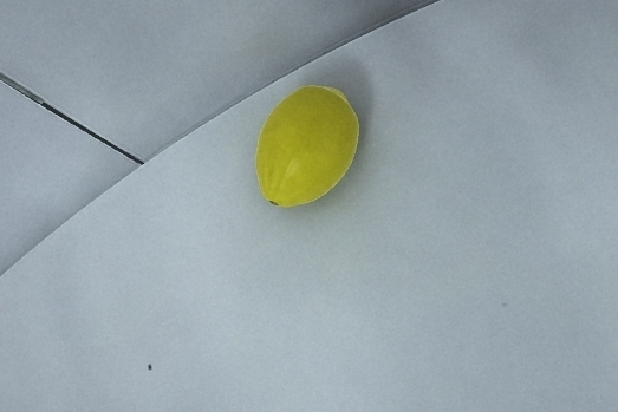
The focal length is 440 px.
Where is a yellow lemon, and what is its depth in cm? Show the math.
Position in the image: (309, 164)
Edges: (298, 204), (315, 86)
Size in the image = sqrt((315 - 298)^2 + (204 - 86)^2) = 119 px
Physical size ≈ 7.6 cm
Distance from the camera = focal length * physical size / size in the image = 440 * 7.6 / 119 = 28.1 cm
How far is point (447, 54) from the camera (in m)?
0.326
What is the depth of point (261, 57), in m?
0.321
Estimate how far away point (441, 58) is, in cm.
32.6
